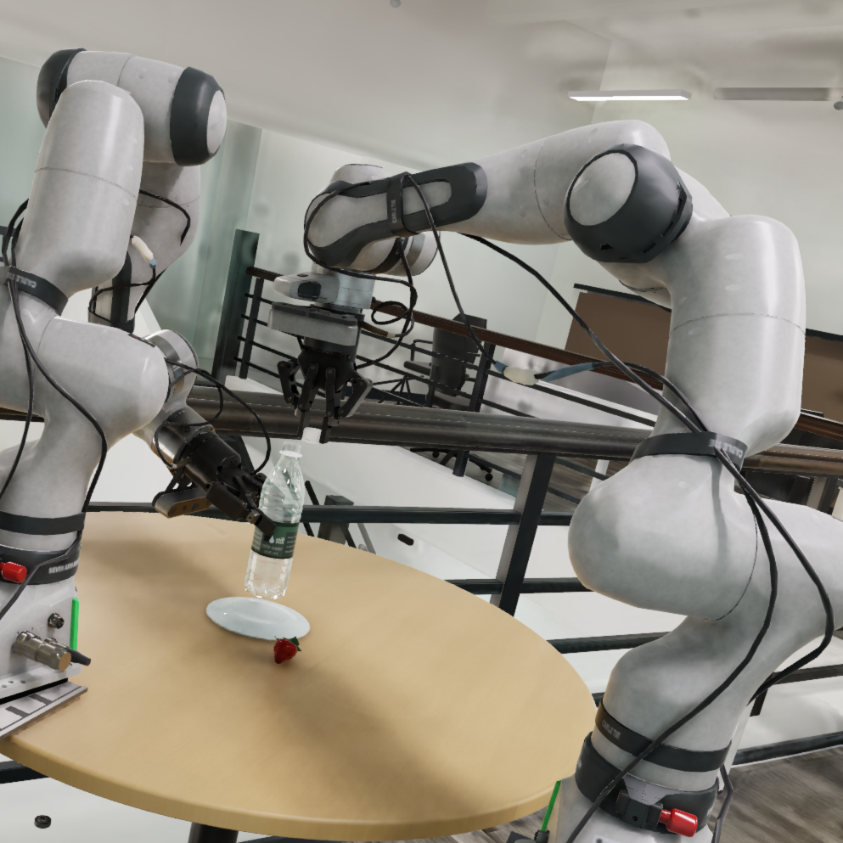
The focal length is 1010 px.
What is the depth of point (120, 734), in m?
1.103
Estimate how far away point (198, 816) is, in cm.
101.1
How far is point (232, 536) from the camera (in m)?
1.875
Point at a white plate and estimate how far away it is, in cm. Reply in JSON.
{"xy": [262, 619], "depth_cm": 148.0}
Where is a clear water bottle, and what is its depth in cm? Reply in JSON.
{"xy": [290, 492], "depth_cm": 141.8}
